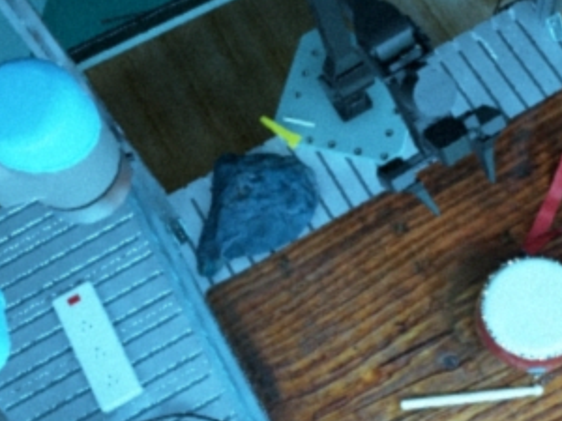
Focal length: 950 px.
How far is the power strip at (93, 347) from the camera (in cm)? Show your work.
True size: about 7.4 cm
Edges: (77, 356), (117, 336)
Apparent size = sqrt((117 - 77)^2 + (356 - 336)^2) = 45 px
Distance from the camera = focal length * true size / apparent size = 950 * 7.4 / 45 = 156.2 cm
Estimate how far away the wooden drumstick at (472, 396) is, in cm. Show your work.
True size: about 22.7 cm
Edges: (401, 405), (543, 389)
Apparent size = sqrt((543 - 401)^2 + (405 - 389)^2) = 143 px
Distance from the camera = focal length * true size / apparent size = 950 * 22.7 / 143 = 150.8 cm
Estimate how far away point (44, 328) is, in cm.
162.6
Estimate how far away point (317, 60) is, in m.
1.766
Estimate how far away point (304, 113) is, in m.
1.736
